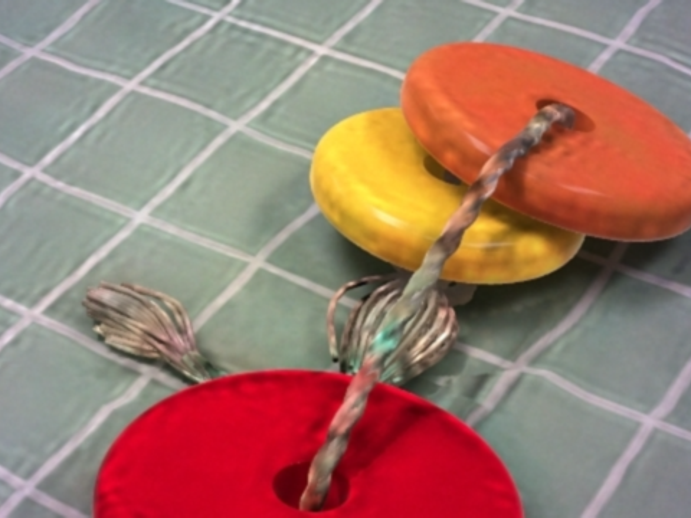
Comparing pixel 609,118 and pixel 425,261, the smaller distance from the camera belongs to pixel 425,261.
Comparing pixel 120,498 and pixel 680,173, the smaller distance from the camera belongs to pixel 120,498.
Comparing pixel 285,517 and pixel 658,137, the smaller distance from the camera belongs to pixel 285,517.
The real-world distance between pixel 350,501 and pixel 680,173 is approximately 0.143 meters.
Pixel 285,517 and pixel 658,137 sit about 0.171 meters from each other.
